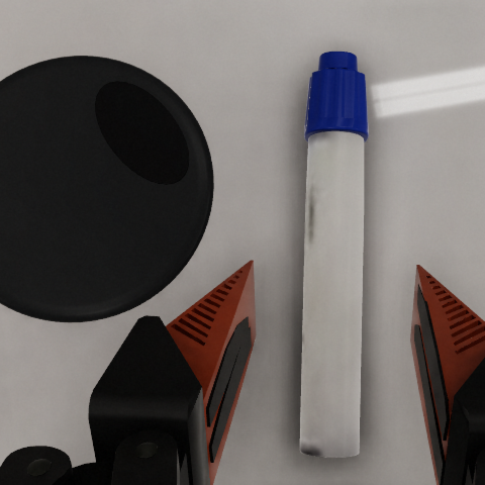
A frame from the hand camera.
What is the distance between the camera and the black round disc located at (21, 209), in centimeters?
about 22.6 centimeters
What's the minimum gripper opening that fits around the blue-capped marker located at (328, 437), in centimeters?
about 1.8 centimeters
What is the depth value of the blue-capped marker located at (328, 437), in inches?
about 7.9 inches
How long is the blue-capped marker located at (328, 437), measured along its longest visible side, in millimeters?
about 124 millimeters
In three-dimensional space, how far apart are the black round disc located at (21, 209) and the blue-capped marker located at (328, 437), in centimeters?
about 12.3 centimeters
